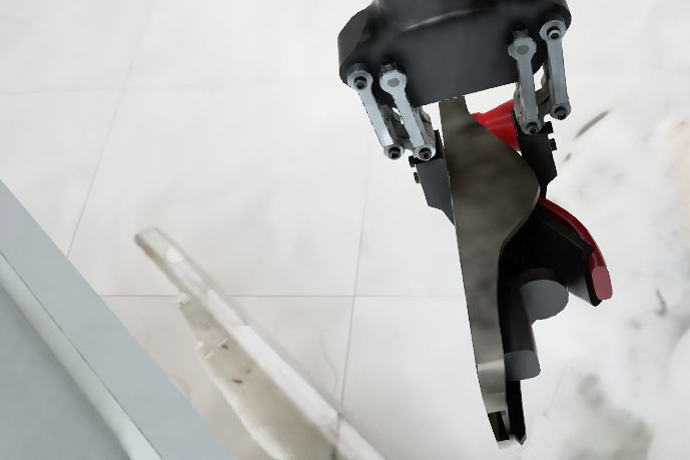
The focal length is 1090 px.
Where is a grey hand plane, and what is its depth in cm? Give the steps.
Pixel: (511, 224)
Edges: (461, 275), (601, 254)
Apparent size = √((601 - 461)² + (275 - 254)²) = 142 px
Real size ≈ 5.8 cm
Depth = focal length · real size / apparent size = 1090 · 5.8 / 142 = 44.5 cm
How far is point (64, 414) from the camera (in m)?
0.47
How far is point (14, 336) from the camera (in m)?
0.50
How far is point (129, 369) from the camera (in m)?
0.37
